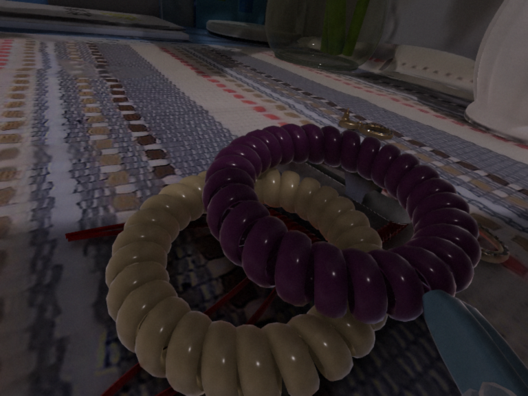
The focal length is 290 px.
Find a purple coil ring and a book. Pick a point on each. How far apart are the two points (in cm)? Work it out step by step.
Purple coil ring: at (246, 220), depth ≈ 4.4 cm
Book: at (115, 20), depth ≈ 35.3 cm
Gap across the image ≈ 28.4 cm
Depth gap = 35.3 − 4.4 = 30.9 cm
Total distance = √(gap across the image² + depth gap²) = √(28.4² + 30.9²) = 42.0 cm
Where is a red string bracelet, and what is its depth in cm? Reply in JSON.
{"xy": [86, 232], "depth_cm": 6.5}
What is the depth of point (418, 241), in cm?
4.5
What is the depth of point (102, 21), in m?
0.339
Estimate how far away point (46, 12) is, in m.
0.339
